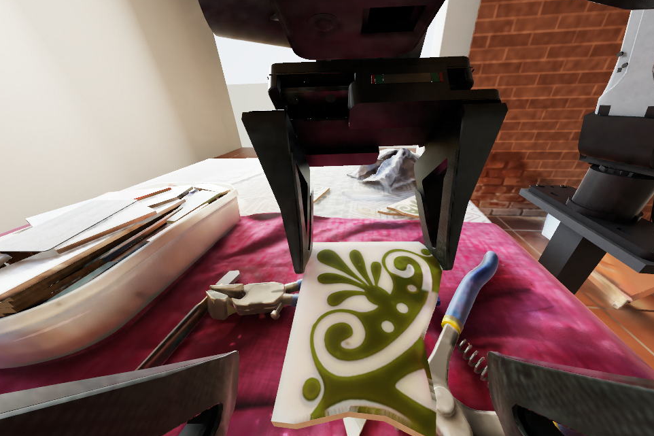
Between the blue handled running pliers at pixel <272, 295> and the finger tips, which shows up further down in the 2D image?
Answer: the finger tips
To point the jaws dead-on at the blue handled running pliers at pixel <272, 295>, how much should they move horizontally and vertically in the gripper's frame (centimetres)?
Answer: 6.5 to the left and 1.1 down
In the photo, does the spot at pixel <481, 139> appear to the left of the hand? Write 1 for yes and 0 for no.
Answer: 0
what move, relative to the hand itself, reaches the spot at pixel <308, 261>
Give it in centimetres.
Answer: 2.4 to the left, 2.5 up and 5.6 forward
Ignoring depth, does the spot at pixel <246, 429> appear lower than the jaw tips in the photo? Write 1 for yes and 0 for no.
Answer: 1
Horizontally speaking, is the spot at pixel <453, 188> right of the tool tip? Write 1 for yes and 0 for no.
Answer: 1
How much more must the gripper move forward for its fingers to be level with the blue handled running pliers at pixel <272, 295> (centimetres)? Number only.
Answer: 12.1
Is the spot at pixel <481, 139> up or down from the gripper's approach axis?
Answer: up
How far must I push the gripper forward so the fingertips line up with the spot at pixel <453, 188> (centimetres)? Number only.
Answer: 3.2
